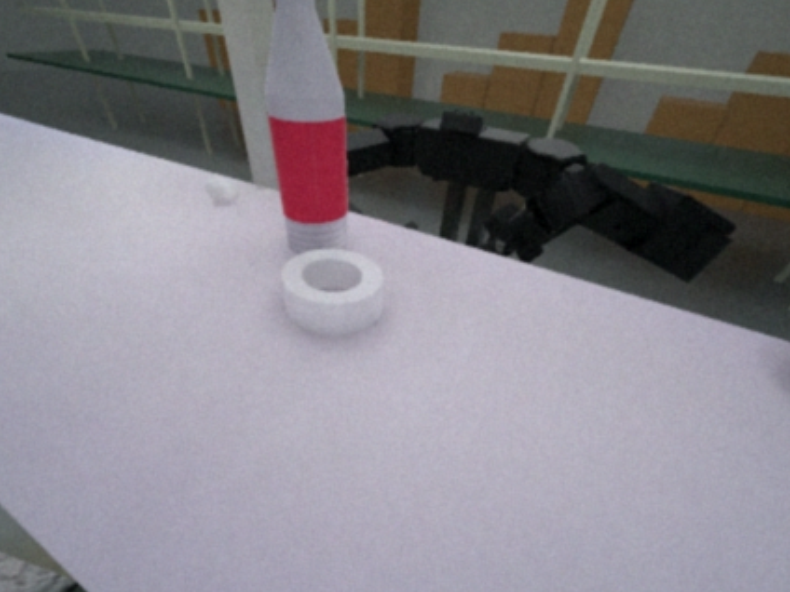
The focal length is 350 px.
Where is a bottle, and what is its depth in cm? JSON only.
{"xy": [291, 99], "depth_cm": 26.7}
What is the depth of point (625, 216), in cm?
54.8
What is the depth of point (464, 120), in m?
0.783
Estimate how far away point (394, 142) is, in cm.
93.2
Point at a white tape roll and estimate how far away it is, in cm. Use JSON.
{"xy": [297, 280], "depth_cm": 27.6}
